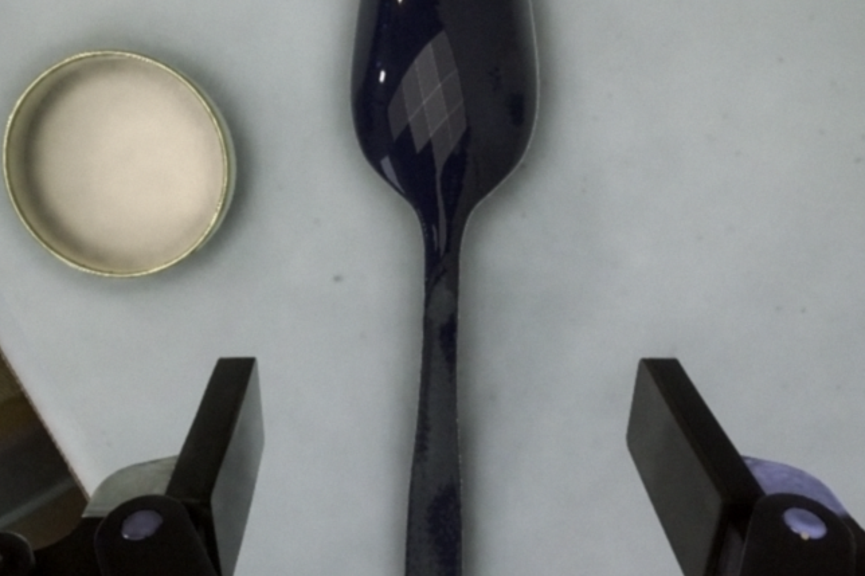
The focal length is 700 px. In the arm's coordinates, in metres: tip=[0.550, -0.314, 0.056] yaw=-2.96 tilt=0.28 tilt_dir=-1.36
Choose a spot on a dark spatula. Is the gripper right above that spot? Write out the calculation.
Dark spatula: pixel (429, 136)
Going straight down, the gripper lands at: (431, 305)
Gap right in the picture ~ -0.001 m
Gap up in the picture ~ 0.048 m
Picture right, in the arm's axes = (cos(yaw), sin(yaw)) = (cos(-2.96), sin(-2.96)) = (-0.984, -0.181)
Picture up, in the arm's axes = (-sin(yaw), cos(yaw)) = (0.181, -0.984)
Move = gap right * picture right + gap up * picture up = -0.001 * (-0.984, -0.181) + 0.048 * (0.181, -0.984) = (0.010, -0.047) m
Target = tip + move = (0.550, -0.314) + (0.010, -0.047) = (0.560, -0.361) m
Length of the move = sqrt(0.010**2 + (-0.047)**2) = 0.048 m
Lined up (within 0.02 m)? 0.048 >= 0.02, so no
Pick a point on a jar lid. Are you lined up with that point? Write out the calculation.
Jar lid: pixel (90, 140)
Going straight down, the gripper lands at: (431, 305)
Gap right in the picture ~ -0.101 m
Gap up in the picture ~ 0.047 m
Picture right, in the arm's axes = (cos(yaw), sin(yaw)) = (cos(-2.96), sin(-2.96)) = (-0.984, -0.181)
Picture up, in the arm's axes = (-sin(yaw), cos(yaw)) = (0.181, -0.984)
Move = gap right * picture right + gap up * picture up = -0.101 * (-0.984, -0.181) + 0.047 * (0.181, -0.984) = (0.108, -0.028) m
Target = tip + move = (0.550, -0.314) + (0.108, -0.028) = (0.658, -0.342) m
Length of the move = sqrt(0.108**2 + (-0.028)**2) = 0.112 m
Lined up (within 0.02 m)? 0.112 >= 0.02, so no
